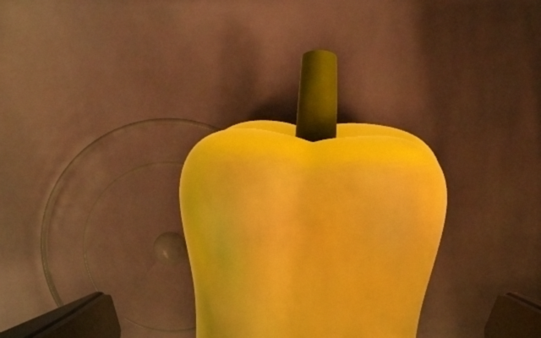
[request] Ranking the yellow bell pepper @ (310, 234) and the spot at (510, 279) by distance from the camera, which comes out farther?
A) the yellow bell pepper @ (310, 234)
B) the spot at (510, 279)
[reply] B)
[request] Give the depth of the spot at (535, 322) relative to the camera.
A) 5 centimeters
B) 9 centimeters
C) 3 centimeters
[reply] B)
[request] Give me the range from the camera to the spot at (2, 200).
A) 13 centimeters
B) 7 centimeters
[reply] A)
